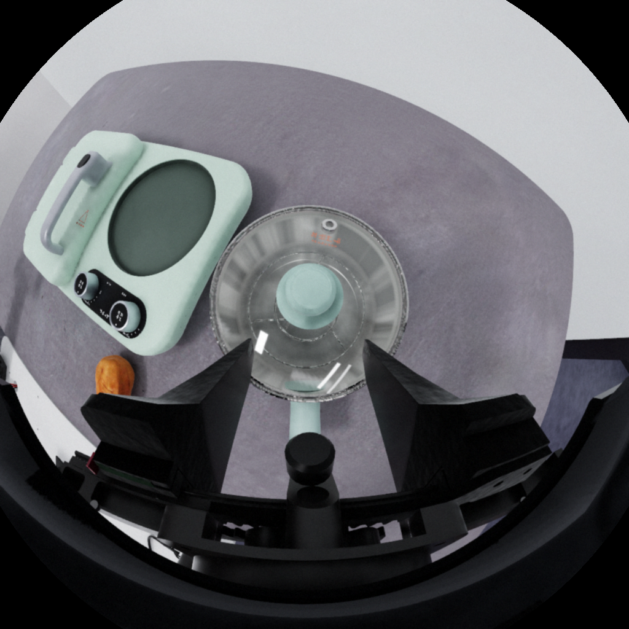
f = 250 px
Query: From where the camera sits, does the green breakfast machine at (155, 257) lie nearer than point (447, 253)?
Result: yes
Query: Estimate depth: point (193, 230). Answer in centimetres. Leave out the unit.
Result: 25.1
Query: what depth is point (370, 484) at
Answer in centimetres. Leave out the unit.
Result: 27.7
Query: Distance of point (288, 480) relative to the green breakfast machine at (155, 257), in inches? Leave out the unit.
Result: 12.5
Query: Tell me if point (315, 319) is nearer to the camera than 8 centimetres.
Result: no
